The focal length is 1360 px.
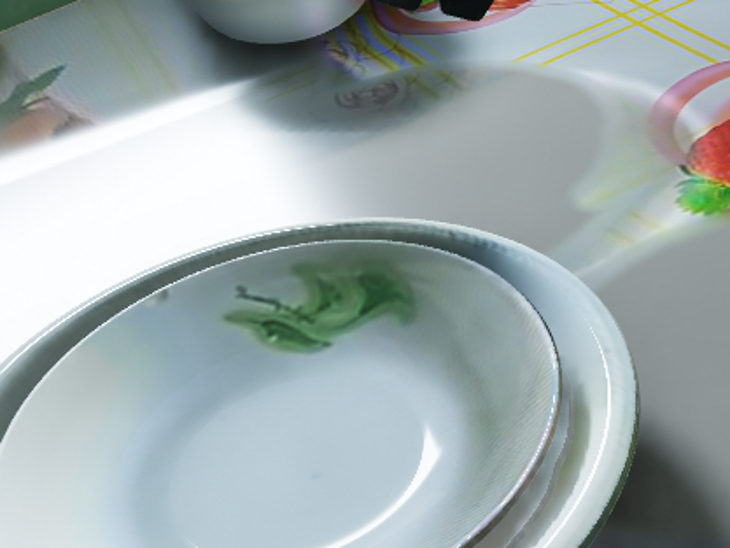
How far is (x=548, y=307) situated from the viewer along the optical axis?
426 millimetres

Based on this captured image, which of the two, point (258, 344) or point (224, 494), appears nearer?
point (224, 494)

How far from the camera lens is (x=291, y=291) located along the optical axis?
18.10 inches

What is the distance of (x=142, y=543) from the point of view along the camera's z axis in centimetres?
39.6

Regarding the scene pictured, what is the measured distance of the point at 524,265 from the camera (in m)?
0.440

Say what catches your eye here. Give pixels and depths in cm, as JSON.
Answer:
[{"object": "white plate", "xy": [343, 475], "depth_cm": 40.6}]

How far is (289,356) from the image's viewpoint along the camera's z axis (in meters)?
0.450

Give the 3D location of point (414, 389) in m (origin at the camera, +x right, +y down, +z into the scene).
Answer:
(0.015, 0.036, 0.426)

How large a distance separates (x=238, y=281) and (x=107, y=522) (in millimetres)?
96

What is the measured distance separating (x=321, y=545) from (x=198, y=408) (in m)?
0.076

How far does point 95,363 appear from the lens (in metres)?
0.444

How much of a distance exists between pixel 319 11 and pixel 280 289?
0.790ft

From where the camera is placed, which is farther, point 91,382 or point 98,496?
point 91,382

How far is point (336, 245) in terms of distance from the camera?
461 mm

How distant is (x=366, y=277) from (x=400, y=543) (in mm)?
110

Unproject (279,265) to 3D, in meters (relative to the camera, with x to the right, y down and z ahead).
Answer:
(-0.028, -0.003, 0.464)

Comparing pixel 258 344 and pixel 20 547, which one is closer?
pixel 20 547

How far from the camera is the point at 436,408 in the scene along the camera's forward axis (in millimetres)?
416
